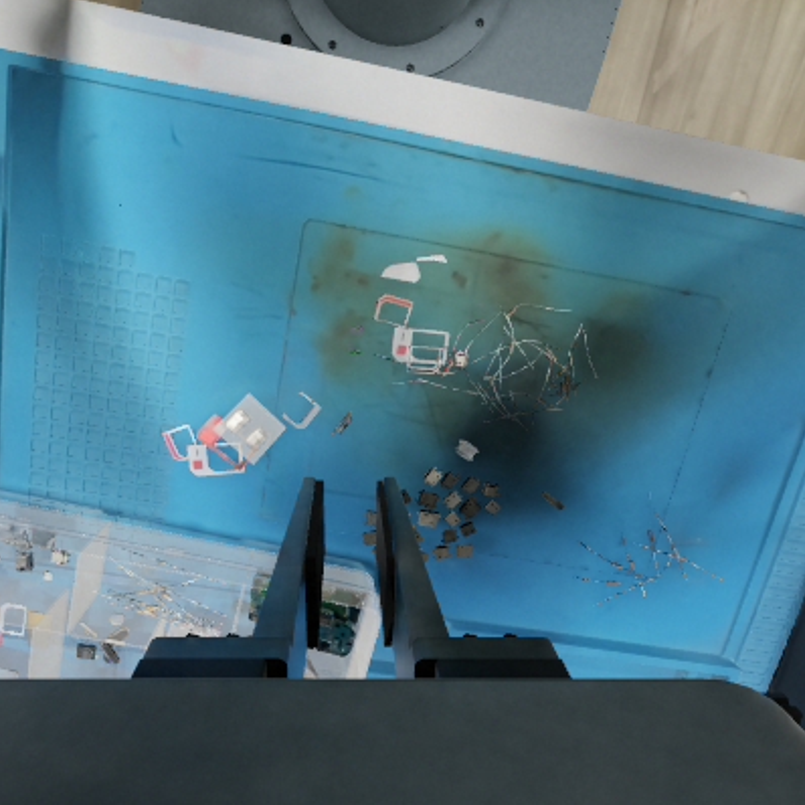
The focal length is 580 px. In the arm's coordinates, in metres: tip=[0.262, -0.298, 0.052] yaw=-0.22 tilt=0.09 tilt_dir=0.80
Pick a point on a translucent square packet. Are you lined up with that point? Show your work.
Translucent square packet: pixel (253, 419)
Going straight down, the gripper lands at: (341, 458)
Gap right in the image ≈ -0.040 m
Gap up in the image ≈ 0.021 m
Image right, in the arm's axes = (cos(yaw), sin(yaw)) = (cos(-0.22), sin(-0.22)) = (0.976, -0.218)
Image up, in the arm's axes = (-sin(yaw), cos(yaw)) = (0.218, 0.976)
Move = gap right * image right + gap up * image up = -0.040 * (0.976, -0.218) + 0.021 * (0.218, 0.976) = (-0.034, 0.029) m
Goal = tip + move = (0.262, -0.298) + (-0.034, 0.029) = (0.228, -0.269) m
Length of the move = sqrt((-0.034)^2 + 0.029^2) = 0.045 m
Lined up (within 0.02 m)? 0.045 >= 0.02, so no
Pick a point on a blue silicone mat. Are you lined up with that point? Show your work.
Blue silicone mat: pixel (55, 298)
Going straight down, the gripper lands at: (341, 458)
Gap right in the image ≈ -0.123 m
Gap up in the image ≈ 0.074 m
Image right, in the arm's axes = (cos(yaw), sin(yaw)) = (cos(-0.22), sin(-0.22)) = (0.976, -0.218)
Image up, in the arm's axes = (-sin(yaw), cos(yaw)) = (0.218, 0.976)
Move = gap right * image right + gap up * image up = -0.123 * (0.976, -0.218) + 0.074 * (0.218, 0.976) = (-0.104, 0.099) m
Goal = tip + move = (0.262, -0.298) + (-0.104, 0.099) = (0.158, -0.199) m
Length of the move = sqrt((-0.104)^2 + 0.099^2) = 0.144 m
Lined up (within 0.02 m)? 0.144 >= 0.02, so no
